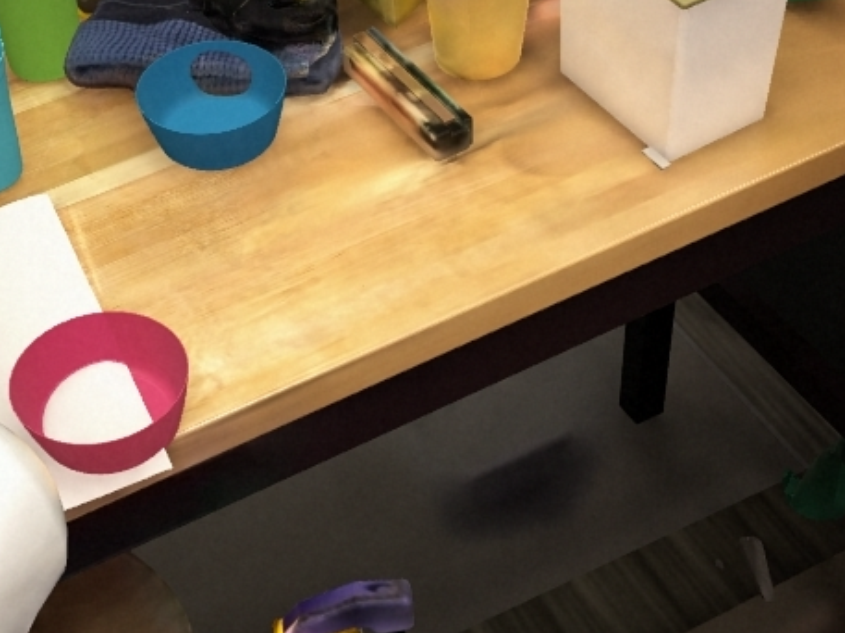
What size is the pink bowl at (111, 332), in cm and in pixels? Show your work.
Actual span ~ 12.2 cm
Opposite edges: (9, 392), (186, 392)
Span in the image = 186 - 9 = 177 px
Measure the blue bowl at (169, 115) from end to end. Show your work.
Actual span ~ 11.8 cm
Opposite edges: (139, 105), (282, 105)
Span in the image = 282 - 139 = 143 px
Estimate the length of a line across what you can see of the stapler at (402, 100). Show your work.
Actual span ~ 4.3 cm
Opposite edges: (389, 114), (426, 75)
Span in the image = sqrt((426 - 389)**2 + (114 - 75)**2) = 54 px
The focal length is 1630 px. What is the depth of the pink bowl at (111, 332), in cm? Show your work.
Distance = focal length * actual span / span in the image = 1630 * 12.2 / 177 = 112.4 cm
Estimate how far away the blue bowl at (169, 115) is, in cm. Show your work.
Distance = focal length * actual span / span in the image = 1630 * 11.8 / 143 = 134.5 cm
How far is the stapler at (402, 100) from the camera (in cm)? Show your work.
Distance = focal length * actual span / span in the image = 1630 * 4.3 / 54 = 129.8 cm
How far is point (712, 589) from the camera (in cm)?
221.8
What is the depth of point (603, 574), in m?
2.243
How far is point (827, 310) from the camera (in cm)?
233.4
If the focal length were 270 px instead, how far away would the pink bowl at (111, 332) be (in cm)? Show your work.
Distance = focal length * actual span / span in the image = 270 * 12.2 / 177 = 18.6 cm
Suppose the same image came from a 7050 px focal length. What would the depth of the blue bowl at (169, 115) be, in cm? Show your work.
Distance = focal length * actual span / span in the image = 7050 * 11.8 / 143 = 581.7 cm
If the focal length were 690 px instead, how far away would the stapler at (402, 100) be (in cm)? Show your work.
Distance = focal length * actual span / span in the image = 690 * 4.3 / 54 = 54.9 cm
